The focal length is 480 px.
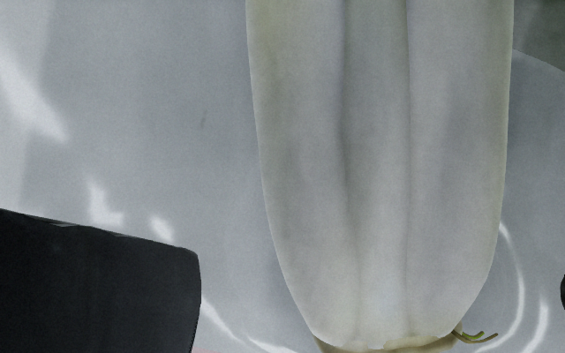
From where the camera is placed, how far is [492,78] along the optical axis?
0.084 meters

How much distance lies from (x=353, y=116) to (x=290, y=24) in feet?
0.066

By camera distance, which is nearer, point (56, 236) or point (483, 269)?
point (56, 236)

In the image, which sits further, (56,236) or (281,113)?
(281,113)

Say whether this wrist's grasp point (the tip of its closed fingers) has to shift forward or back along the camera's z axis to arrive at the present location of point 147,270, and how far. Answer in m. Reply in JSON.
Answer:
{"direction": "back", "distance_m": 0.029}

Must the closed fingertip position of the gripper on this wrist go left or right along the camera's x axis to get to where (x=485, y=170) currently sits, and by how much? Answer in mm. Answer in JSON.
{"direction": "right", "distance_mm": 18}

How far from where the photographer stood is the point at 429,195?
0.288 feet

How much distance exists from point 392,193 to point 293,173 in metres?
0.018

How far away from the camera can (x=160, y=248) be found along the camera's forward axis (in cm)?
6.1

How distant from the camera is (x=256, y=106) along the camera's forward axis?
9.7 cm

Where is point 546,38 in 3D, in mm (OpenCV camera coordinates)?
(70, -36, 128)

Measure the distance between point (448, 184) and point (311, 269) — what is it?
3.0 cm

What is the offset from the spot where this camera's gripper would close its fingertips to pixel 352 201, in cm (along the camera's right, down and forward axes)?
(-0.5, -0.6, 0.5)

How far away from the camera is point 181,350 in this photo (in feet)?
0.244

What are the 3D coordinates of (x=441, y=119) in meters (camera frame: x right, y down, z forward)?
(0.028, -0.010, 0.085)

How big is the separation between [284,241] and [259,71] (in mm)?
34

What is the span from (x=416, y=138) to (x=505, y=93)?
0.019 meters

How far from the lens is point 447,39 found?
3.27 inches

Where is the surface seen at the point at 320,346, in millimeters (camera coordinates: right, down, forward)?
(8, 37, 106)

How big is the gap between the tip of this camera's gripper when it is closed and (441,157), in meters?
0.017

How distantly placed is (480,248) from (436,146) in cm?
2.2

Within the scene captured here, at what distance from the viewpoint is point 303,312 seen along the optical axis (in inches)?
4.08

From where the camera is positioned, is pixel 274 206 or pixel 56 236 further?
pixel 274 206

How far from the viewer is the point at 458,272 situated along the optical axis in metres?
0.092

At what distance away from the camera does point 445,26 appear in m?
0.083
